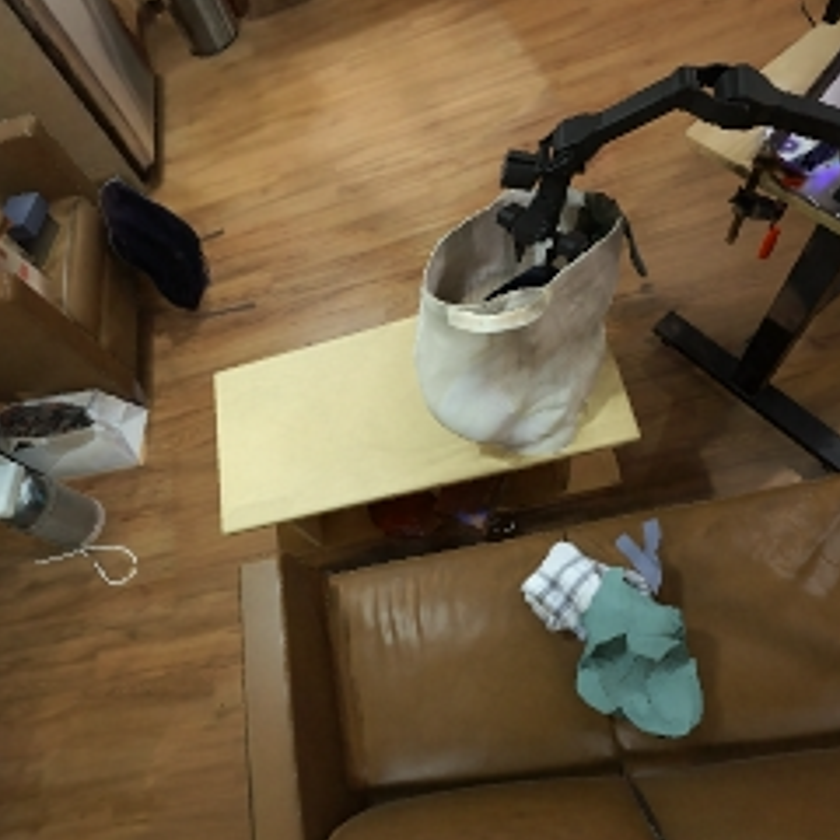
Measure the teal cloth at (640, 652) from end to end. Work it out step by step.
Real span ≈ 26.1 cm
Edges: (640, 595), (640, 731)
Span in pixels = 731 − 595 = 136 px
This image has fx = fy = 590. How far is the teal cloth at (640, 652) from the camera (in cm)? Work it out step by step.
Depth = focal length × real span / span in pixels = 590 × 26.1 / 136 = 113.2 cm
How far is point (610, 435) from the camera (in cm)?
138.2
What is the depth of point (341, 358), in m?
1.631
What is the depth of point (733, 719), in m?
1.157
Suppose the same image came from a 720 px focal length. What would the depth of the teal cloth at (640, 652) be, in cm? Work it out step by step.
Depth = focal length × real span / span in pixels = 720 × 26.1 / 136 = 138.2 cm
